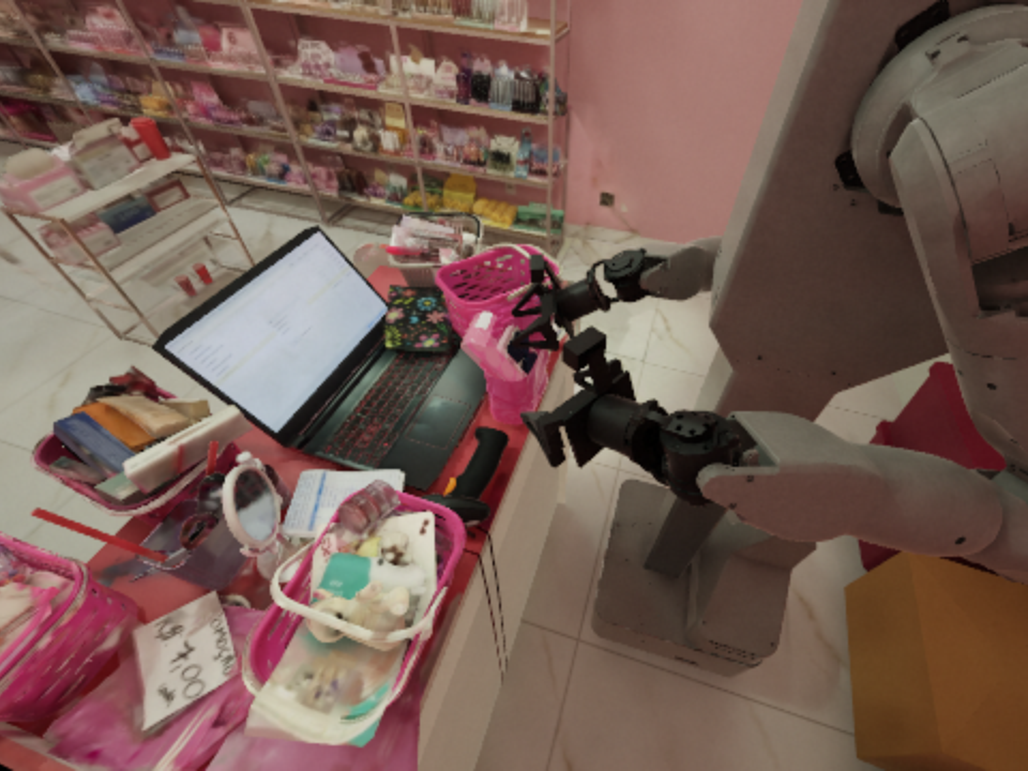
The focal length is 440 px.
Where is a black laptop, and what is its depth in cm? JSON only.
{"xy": [305, 288], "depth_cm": 81.4}
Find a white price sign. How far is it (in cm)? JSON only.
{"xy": [170, 682], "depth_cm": 52.9}
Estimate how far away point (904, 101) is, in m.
0.369
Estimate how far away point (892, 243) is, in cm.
50.1
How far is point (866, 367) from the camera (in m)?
0.627
